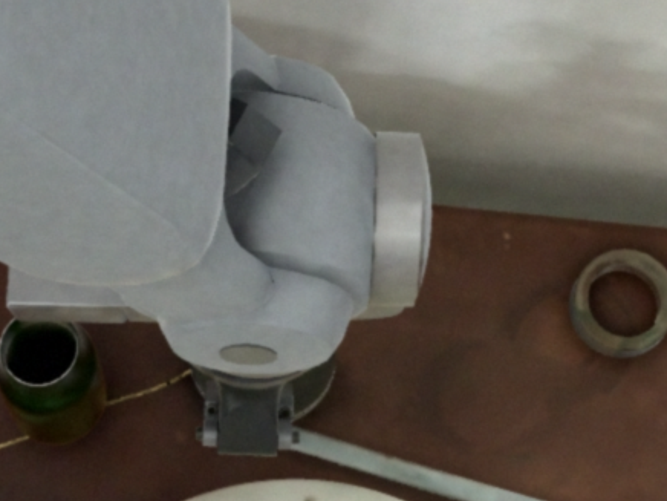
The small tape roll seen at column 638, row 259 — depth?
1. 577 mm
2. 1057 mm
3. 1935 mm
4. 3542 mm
2.
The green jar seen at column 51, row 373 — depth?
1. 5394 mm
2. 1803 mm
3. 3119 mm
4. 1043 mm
4.
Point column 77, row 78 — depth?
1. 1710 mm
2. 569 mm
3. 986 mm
2.
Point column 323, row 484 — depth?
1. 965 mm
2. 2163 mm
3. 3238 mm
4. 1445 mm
1.
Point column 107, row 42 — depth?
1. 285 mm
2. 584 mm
2.
